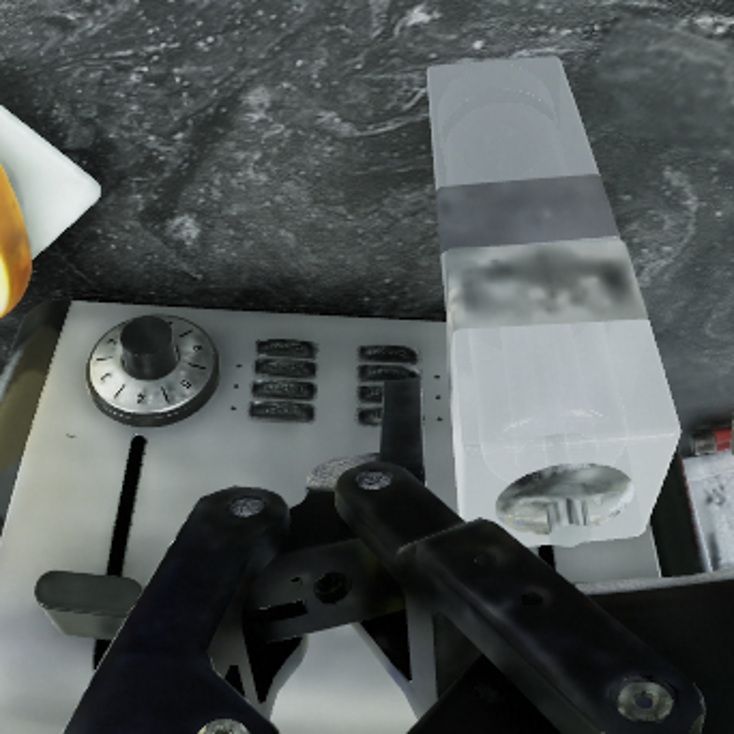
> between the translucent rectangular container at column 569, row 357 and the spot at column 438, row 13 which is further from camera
The spot at column 438, row 13.
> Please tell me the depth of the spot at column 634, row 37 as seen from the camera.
24.4 cm.
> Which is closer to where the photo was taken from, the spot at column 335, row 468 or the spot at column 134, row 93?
The spot at column 335, row 468.
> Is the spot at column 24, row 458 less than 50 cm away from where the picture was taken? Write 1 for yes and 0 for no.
1
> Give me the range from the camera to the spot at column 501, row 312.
18.0 cm.
